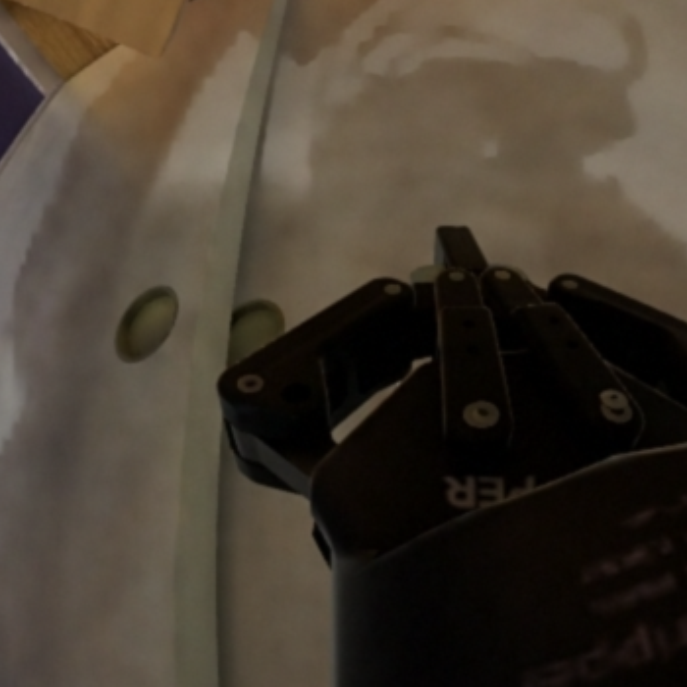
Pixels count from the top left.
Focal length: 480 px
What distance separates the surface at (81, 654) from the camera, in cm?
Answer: 21.2
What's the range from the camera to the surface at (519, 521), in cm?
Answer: 4.1
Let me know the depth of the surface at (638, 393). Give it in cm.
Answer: 8.5
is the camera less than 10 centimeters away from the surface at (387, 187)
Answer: no
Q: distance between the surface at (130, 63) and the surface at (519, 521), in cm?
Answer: 96.9
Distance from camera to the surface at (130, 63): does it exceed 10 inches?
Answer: yes
